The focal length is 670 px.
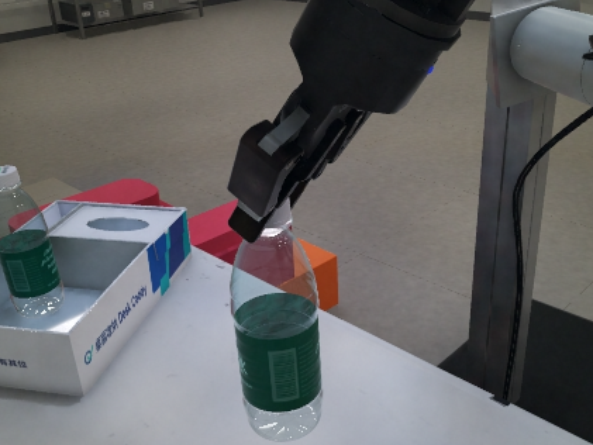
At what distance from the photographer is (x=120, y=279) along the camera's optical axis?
2.519ft

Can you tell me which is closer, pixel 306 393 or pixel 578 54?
pixel 306 393

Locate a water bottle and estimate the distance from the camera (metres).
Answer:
[261, 321], 0.446 metres

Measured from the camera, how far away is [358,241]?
2122mm

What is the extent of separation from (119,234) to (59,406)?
0.818ft

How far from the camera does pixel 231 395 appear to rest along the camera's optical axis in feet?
2.283

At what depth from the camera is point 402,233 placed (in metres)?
2.157

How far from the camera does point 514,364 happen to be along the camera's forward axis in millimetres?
1200

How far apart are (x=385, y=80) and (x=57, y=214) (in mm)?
749

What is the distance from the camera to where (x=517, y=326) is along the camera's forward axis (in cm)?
112.2

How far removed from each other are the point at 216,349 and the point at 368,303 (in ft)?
3.535

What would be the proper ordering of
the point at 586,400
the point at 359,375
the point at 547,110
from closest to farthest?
the point at 359,375 → the point at 547,110 → the point at 586,400

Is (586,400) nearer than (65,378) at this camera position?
No

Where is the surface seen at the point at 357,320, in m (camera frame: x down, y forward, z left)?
(0.255, 1.735, -0.158)

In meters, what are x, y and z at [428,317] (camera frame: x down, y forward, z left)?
(0.247, 1.728, -0.344)

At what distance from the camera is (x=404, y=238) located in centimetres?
212.1

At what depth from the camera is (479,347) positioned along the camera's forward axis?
1192 millimetres

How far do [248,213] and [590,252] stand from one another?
1.818 m
